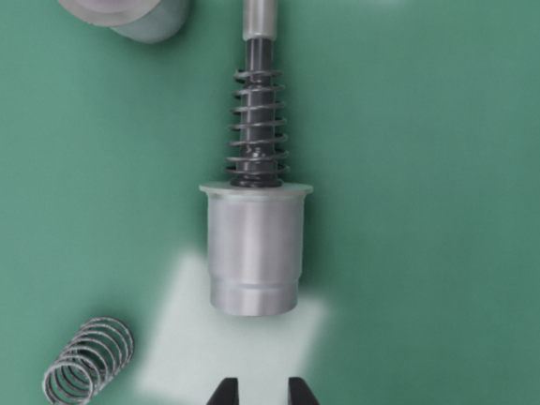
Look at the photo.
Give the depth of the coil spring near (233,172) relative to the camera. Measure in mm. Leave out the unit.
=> 122
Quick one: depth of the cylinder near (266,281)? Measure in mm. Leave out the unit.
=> 118
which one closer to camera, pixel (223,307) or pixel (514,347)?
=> pixel (223,307)
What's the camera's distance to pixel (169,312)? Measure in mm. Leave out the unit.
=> 146
